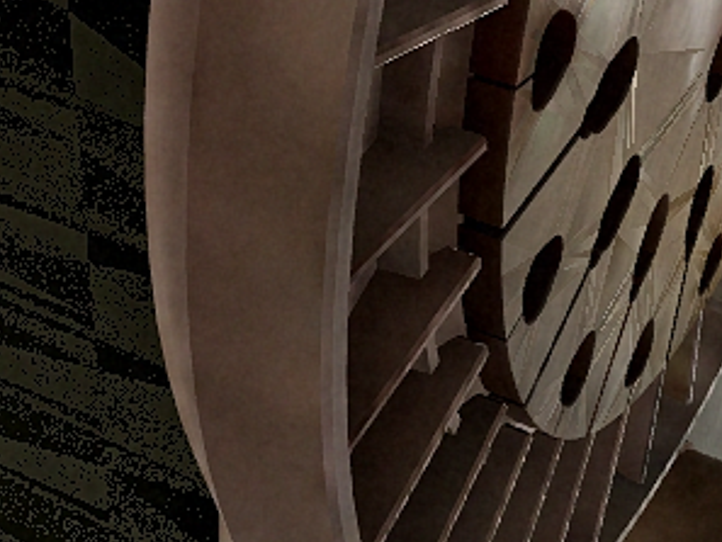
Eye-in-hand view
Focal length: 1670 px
Which object lies further away from the lens, the point at (159, 59) or the point at (608, 23)? Tell me briefly.
The more distant is the point at (608, 23).
Depth estimate for the point at (497, 76), please. Tell me briefly.
Its depth is about 0.133 m.
What depth would a depth sensor at the camera report for the point at (195, 261)? Tell me briefly.
It's 0.119 m away.
Length of the straight line joining the point at (608, 23) and the point at (667, 193)? Tell me briefly.
My estimate is 0.043 m.
Estimate how far the point at (497, 76) lies from the point at (159, 59) in the physical scene. Tell me briefly.
It's about 0.029 m.
Judging from the image, how far is the point at (570, 460) from the point at (341, 334)? Tell me briefly.
It's about 0.090 m.
closer one? the point at (570, 460) / the point at (341, 334)
Tell me briefly.
The point at (341, 334), by the look of it.
what depth is the point at (667, 193) at
Tell me briefly.
Its depth is about 0.188 m.
